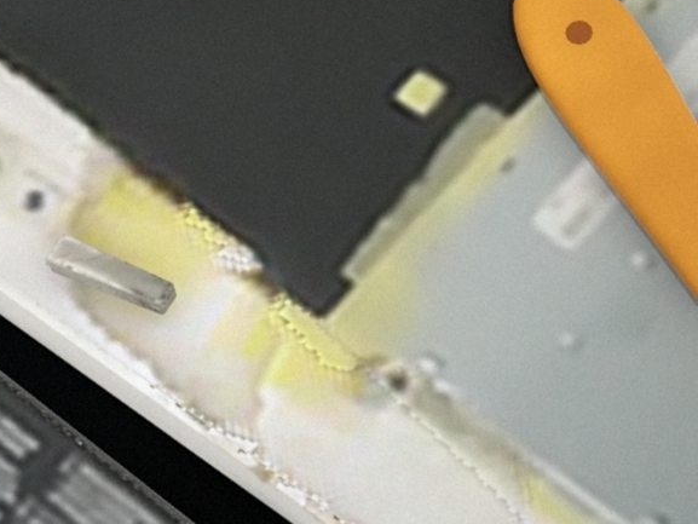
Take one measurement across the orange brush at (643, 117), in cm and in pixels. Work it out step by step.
Physical span ≈ 1.8 cm
Edges: (588, 154), (680, 93)
Span in pixels = sqrt((680 - 588)^2 + (154 - 93)^2) = 110 px
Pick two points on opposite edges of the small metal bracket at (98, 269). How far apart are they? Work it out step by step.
Physical span ≈ 2.2 cm
Edges: (53, 250), (171, 302)
Span in pixels = sqrt((171 - 53)^2 + (302 - 250)^2) = 129 px
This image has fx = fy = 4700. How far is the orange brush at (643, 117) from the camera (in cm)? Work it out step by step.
Distance = focal length * physical span / span in pixels = 4700 * 1.8 / 110 = 76.9 cm
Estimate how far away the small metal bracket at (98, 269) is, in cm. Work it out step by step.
Distance = focal length * physical span / span in pixels = 4700 * 2.2 / 129 = 80.2 cm
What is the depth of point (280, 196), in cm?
77.4
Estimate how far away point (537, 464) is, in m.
0.743
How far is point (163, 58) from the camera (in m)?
0.791
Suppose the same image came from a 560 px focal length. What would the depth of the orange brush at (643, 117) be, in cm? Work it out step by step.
Distance = focal length * physical span / span in pixels = 560 * 1.8 / 110 = 9.2 cm
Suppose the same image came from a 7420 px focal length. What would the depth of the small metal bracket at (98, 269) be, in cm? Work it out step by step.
Distance = focal length * physical span / span in pixels = 7420 * 2.2 / 129 = 126.5 cm
